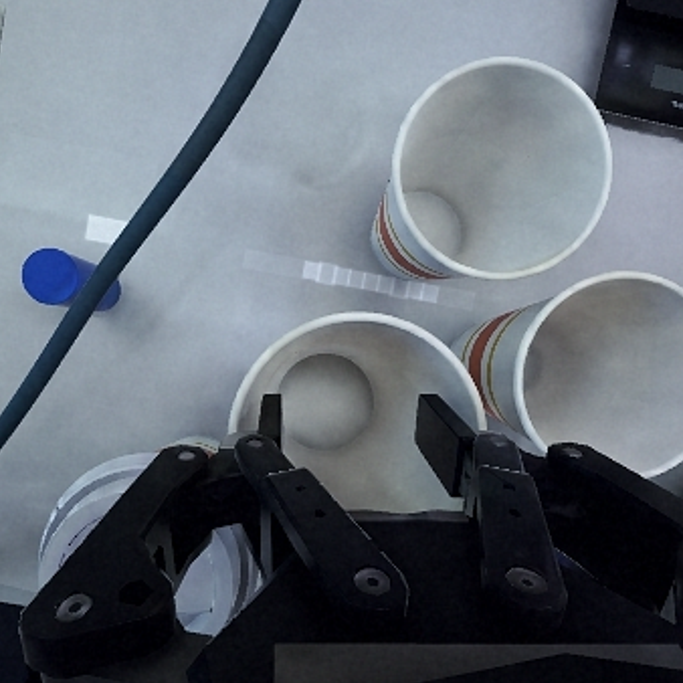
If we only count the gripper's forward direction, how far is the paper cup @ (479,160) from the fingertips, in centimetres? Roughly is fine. 10
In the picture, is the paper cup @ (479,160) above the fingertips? yes
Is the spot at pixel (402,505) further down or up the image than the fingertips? down
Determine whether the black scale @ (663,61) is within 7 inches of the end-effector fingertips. no
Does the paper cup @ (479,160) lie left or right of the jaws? right
